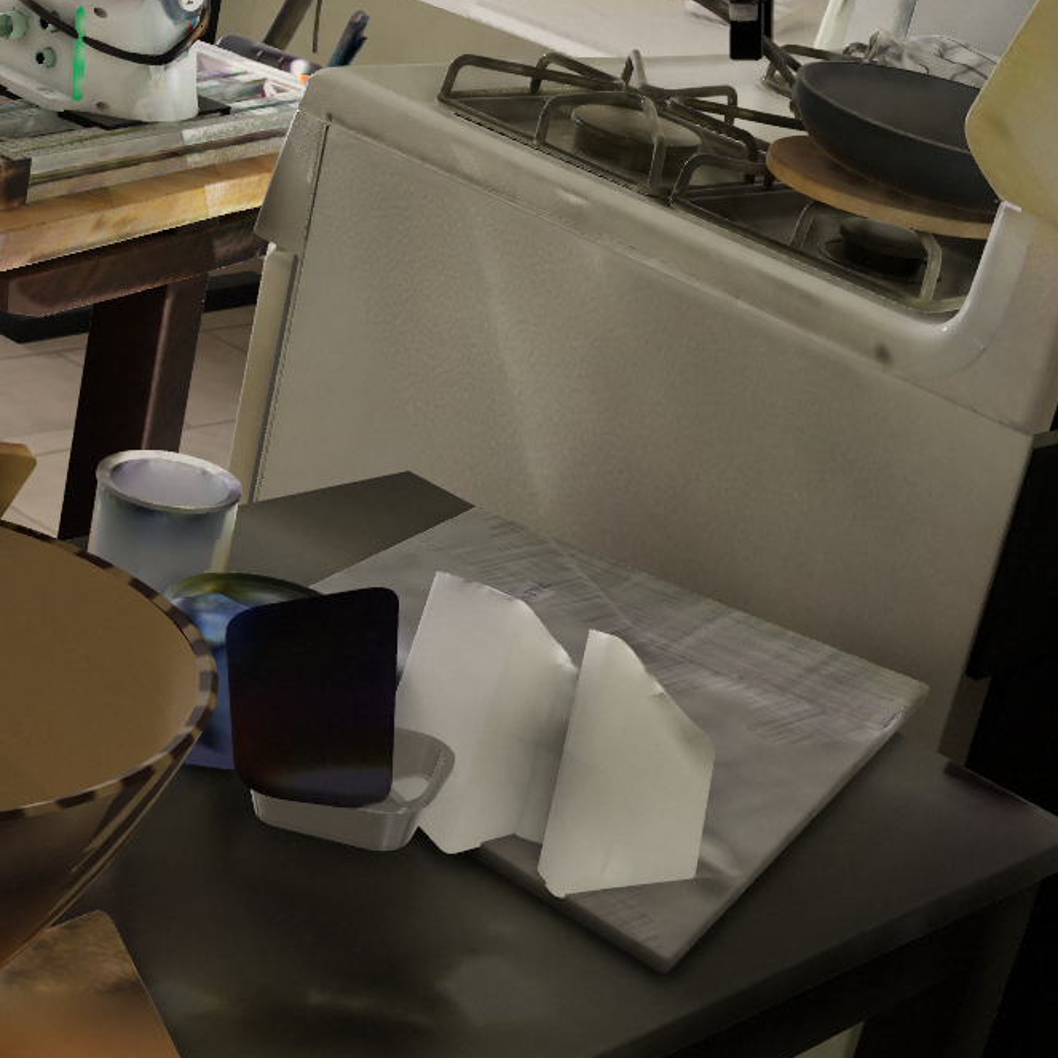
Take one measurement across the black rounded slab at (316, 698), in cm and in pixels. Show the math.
True size ≈ 8.2 cm
Opposite edges: (229, 698), (395, 698)
Size in pixels = 395 − 229 = 166 px
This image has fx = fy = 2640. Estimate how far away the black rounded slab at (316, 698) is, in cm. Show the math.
Distance from the camera = focal length × true size ÷ size in pixels = 2640 × 8.2 ÷ 166 = 130.4 cm
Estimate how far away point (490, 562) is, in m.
1.558
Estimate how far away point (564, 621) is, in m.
1.500
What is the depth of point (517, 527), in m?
1.617
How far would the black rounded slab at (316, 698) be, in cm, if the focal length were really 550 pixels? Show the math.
Distance from the camera = focal length × true size ÷ size in pixels = 550 × 8.2 ÷ 166 = 27.2 cm
